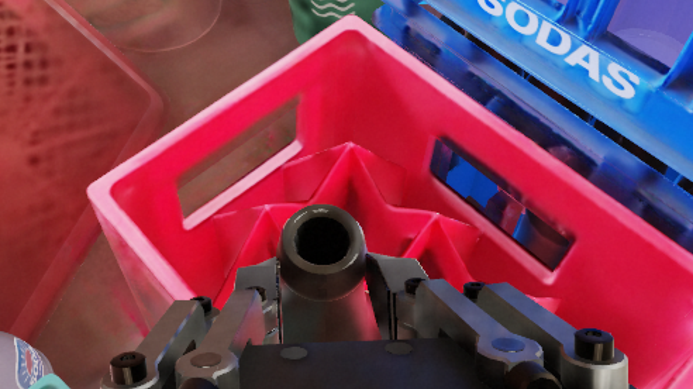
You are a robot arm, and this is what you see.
Q: What direction, left or right, puts the gripper in line with the blue plastic crate at (585, 69)?
A: right
Q: How far does the blue plastic crate at (585, 69) lie from the point of view of this shot? Spell it out.
A: five hundred seventy-nine millimetres
Q: What is the vertical displacement of the blue plastic crate at (585, 69) from the gripper axis in the gripper's frame? Spell it out.
A: up: forty-eight millimetres
